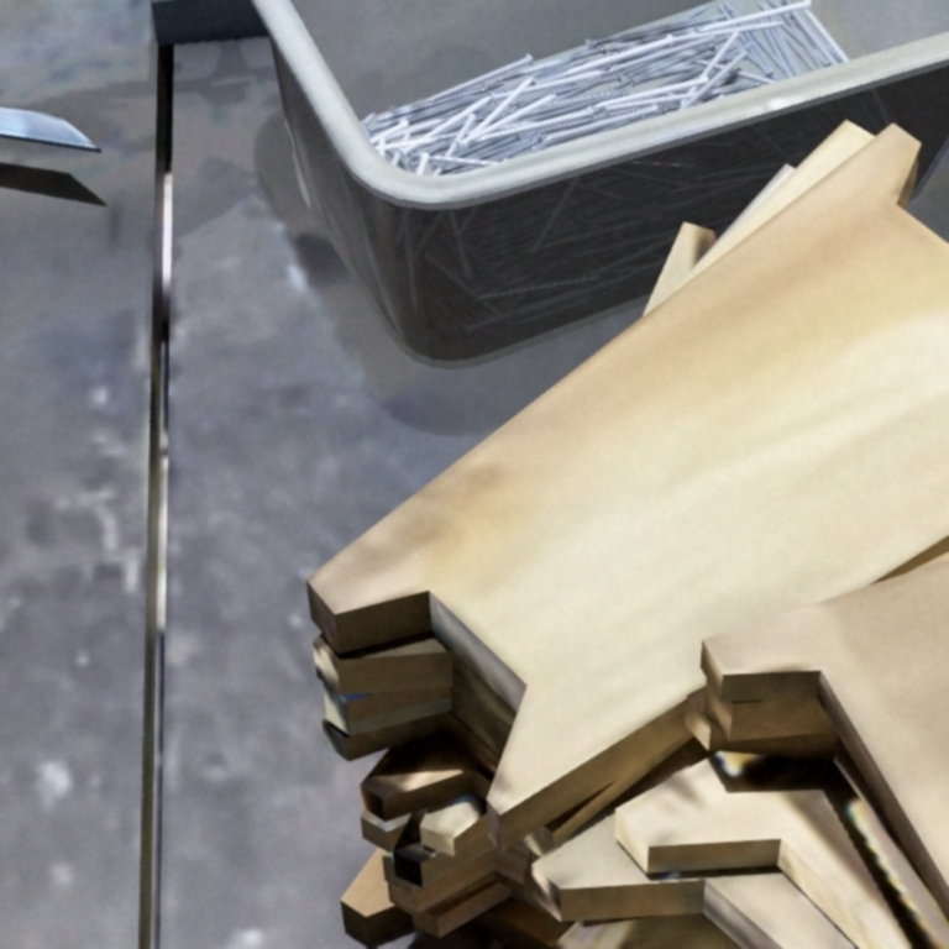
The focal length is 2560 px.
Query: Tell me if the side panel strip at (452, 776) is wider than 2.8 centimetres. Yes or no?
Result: no
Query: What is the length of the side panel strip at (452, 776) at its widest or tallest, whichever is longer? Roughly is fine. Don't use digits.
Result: two centimetres
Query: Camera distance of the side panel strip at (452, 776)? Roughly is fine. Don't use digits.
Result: forty-six centimetres
